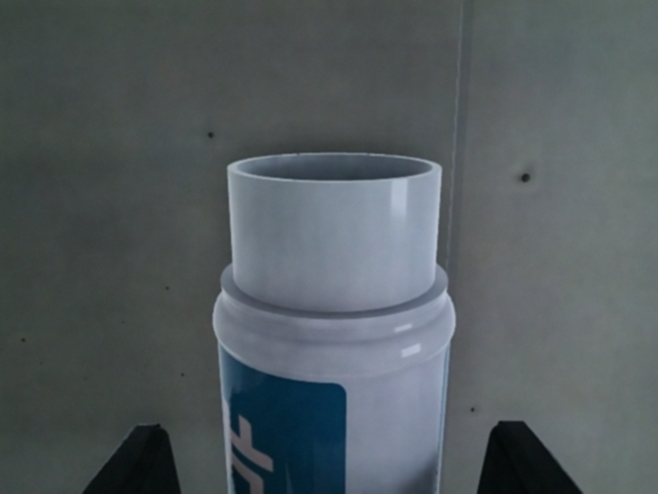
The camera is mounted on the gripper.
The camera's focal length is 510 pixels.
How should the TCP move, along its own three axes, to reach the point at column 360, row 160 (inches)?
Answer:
right by 0.2 inches, then up by 1.8 inches, then forward by 0.9 inches
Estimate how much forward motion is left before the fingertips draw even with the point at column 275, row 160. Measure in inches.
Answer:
0.8 inches
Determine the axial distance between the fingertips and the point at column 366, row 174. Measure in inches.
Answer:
0.9 inches
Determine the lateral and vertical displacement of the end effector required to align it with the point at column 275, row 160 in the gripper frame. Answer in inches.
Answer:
left by 0.3 inches, then up by 1.9 inches
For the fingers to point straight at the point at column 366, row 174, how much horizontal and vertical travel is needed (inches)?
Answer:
right by 0.3 inches, then up by 1.8 inches
